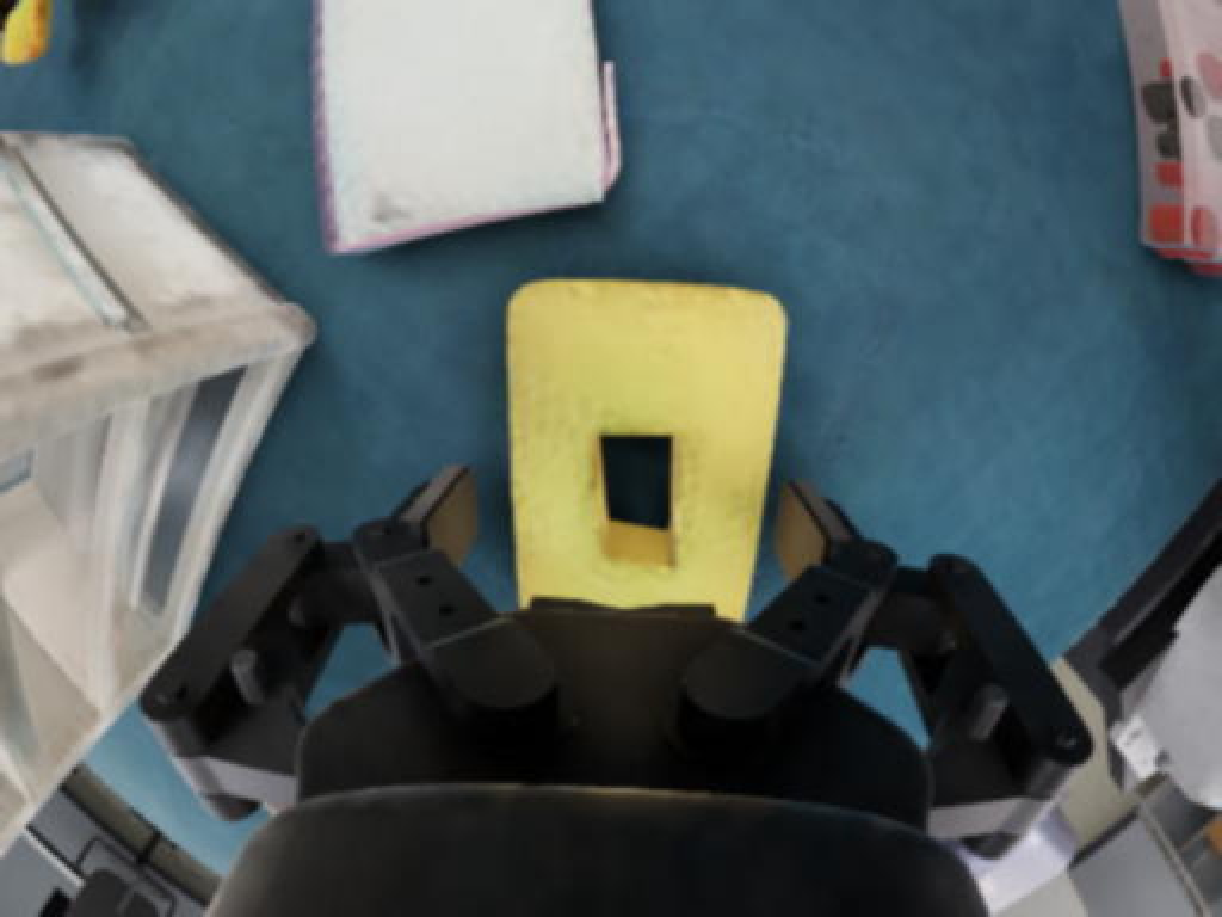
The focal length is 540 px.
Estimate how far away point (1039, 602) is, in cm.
18.3
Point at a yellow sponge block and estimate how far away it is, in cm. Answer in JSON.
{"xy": [612, 376], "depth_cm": 13.3}
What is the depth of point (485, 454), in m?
0.168
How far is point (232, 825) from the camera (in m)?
0.298
